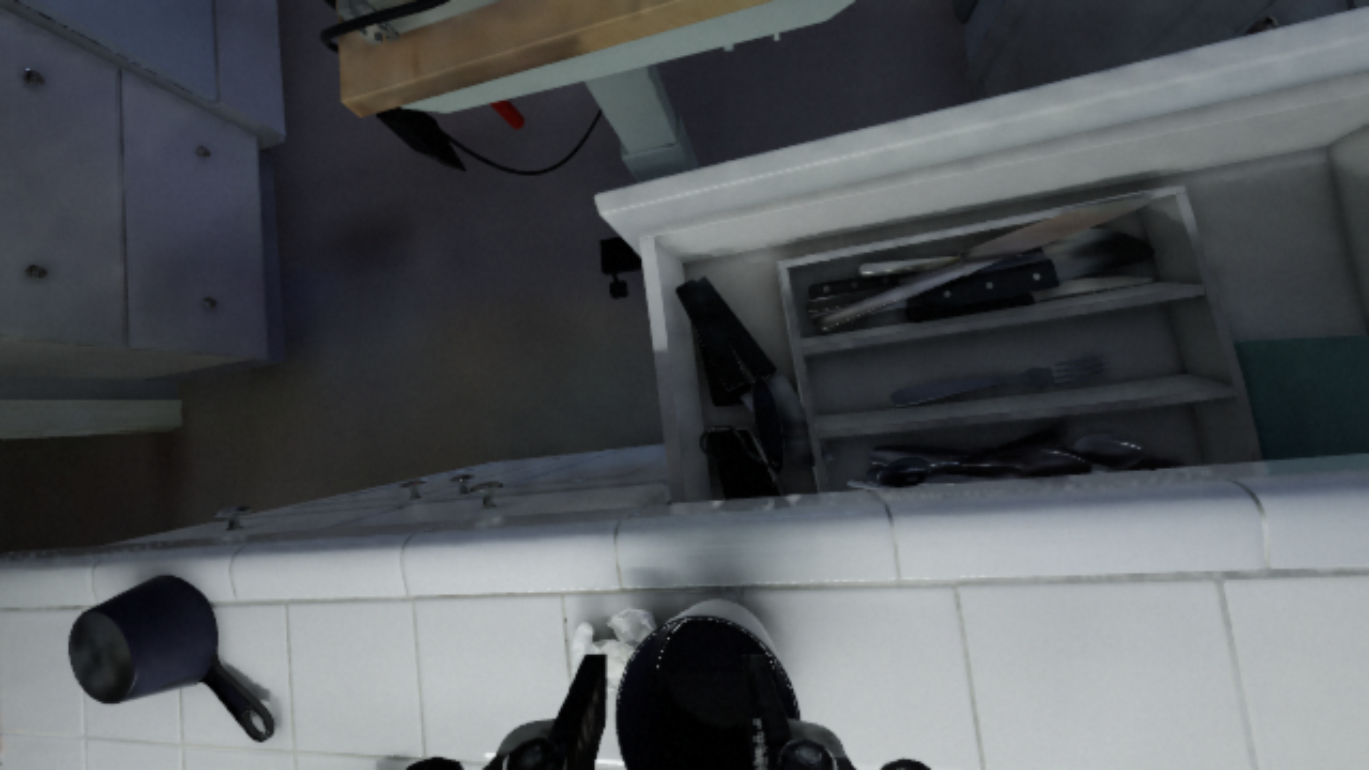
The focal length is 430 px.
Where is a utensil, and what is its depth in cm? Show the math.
Position in the image: (790, 420)
Edge pixels: (699, 280), (805, 470)
Apparent span = √((805 - 699)² + (470 - 280)²) = 218 px
True span ≈ 19.7 cm
Depth = focal length · true span / apparent span = 430 · 19.7 / 218 = 38.9 cm
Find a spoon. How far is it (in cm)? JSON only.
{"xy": [1038, 465], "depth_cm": 35.8}
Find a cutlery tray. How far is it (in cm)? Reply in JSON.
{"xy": [1198, 392], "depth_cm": 31.6}
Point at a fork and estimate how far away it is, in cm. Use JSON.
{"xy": [935, 392], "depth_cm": 38.3}
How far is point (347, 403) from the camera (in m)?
1.463
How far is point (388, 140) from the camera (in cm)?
146.9
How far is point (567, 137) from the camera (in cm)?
132.1
